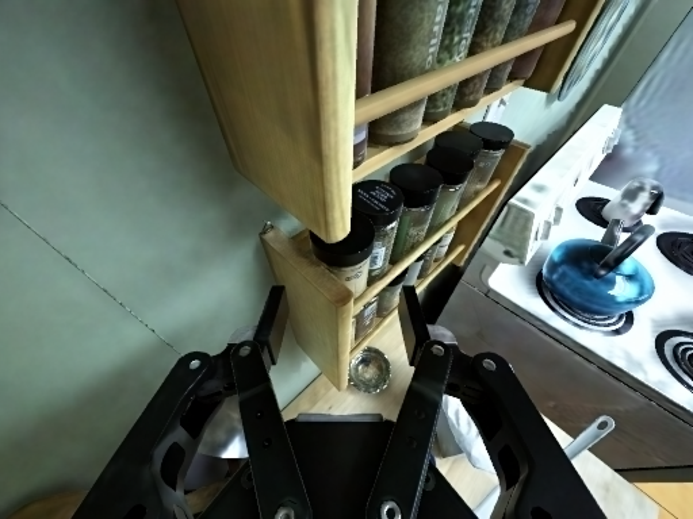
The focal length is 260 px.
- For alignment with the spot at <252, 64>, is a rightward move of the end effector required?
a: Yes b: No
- b: No
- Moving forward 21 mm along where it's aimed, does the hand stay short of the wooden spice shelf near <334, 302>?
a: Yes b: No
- b: No
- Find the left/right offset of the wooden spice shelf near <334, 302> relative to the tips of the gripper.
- left: 6 mm
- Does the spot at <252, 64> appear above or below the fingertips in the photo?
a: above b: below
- a: above
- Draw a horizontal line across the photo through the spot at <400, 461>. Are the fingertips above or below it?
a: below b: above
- b: above
